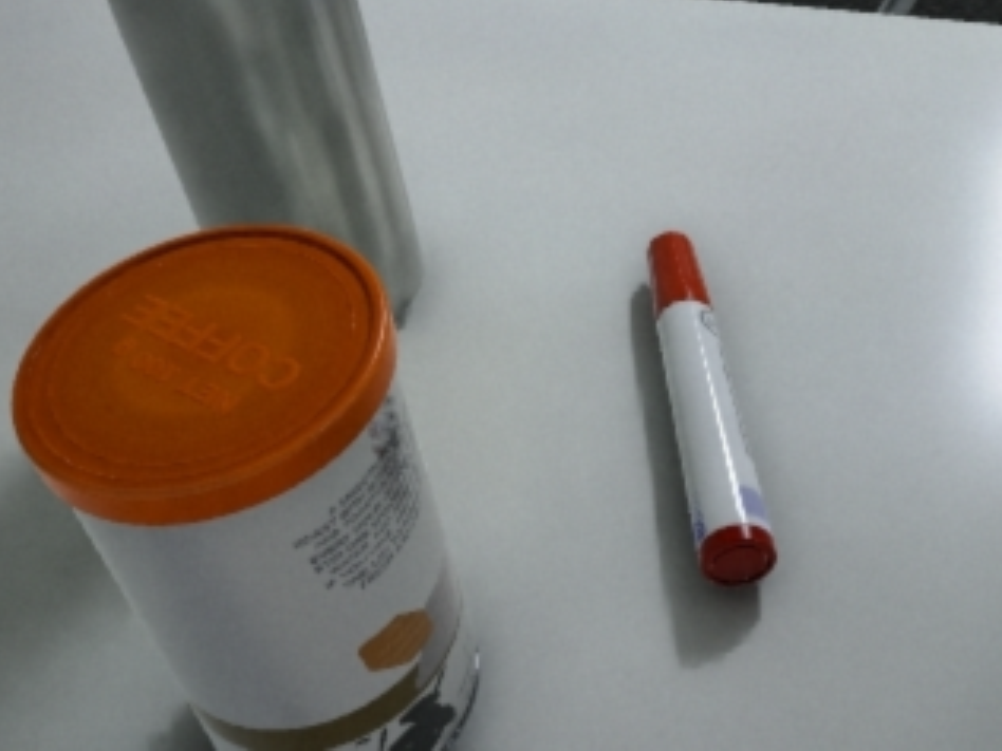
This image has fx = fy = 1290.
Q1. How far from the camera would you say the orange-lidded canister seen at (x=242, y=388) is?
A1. The distance between the lens and the orange-lidded canister seen at (x=242, y=388) is 25.3 cm.

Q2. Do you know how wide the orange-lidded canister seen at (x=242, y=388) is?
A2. The estimated width of the orange-lidded canister seen at (x=242, y=388) is 7.4 cm.

